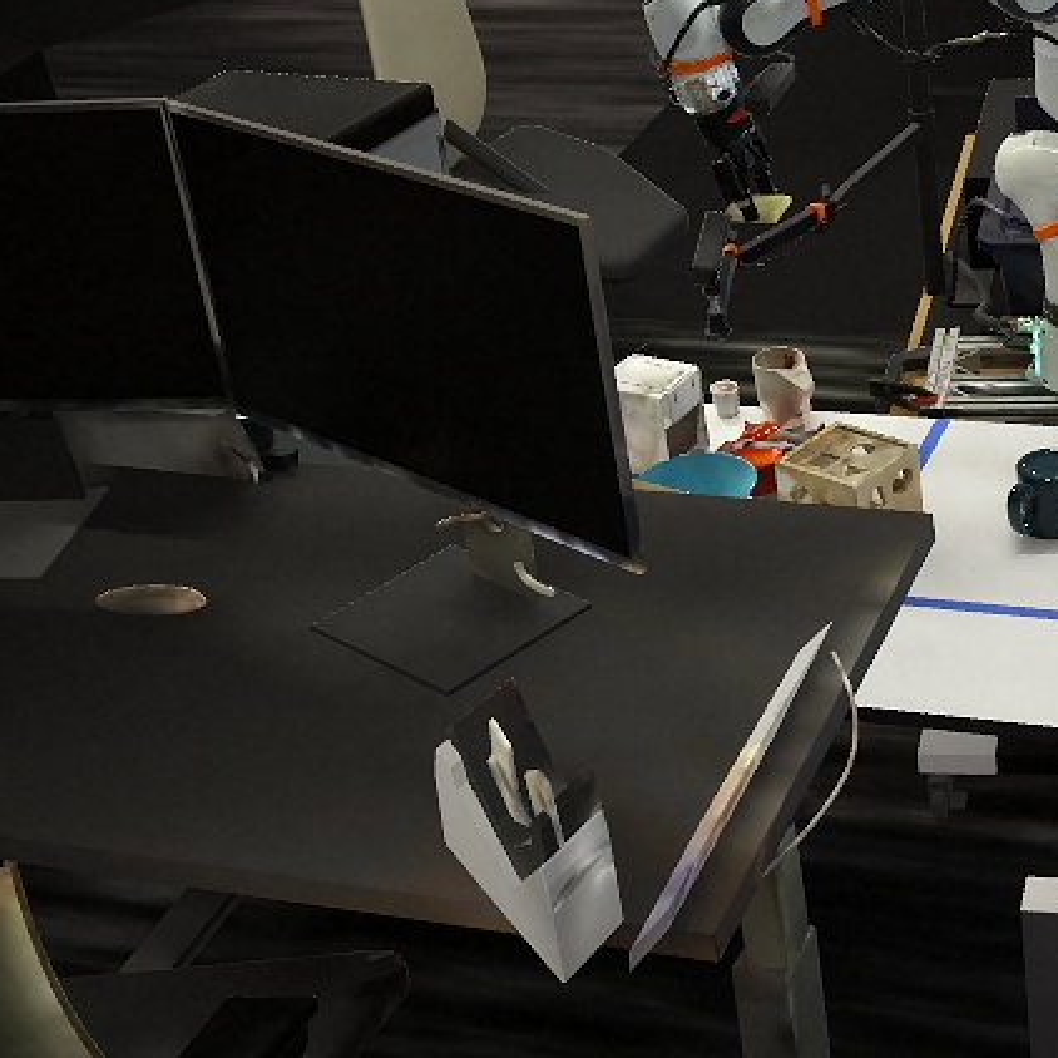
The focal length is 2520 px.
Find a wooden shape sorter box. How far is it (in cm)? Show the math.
Position in the image: (813, 482)
Opposite edges: (777, 459), (919, 470)
Size in pixels = √((919 − 777)² + (470 − 459)²) = 142 px
Real size ≈ 19.7 cm
Distance = focal length × real size ÷ size in pixels = 2520 × 19.7 ÷ 142 = 349.6 cm
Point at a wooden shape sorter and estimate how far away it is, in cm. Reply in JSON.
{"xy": [841, 445], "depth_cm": 348.1}
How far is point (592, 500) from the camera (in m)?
2.342
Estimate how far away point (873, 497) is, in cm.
355.3
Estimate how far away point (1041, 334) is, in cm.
381.7
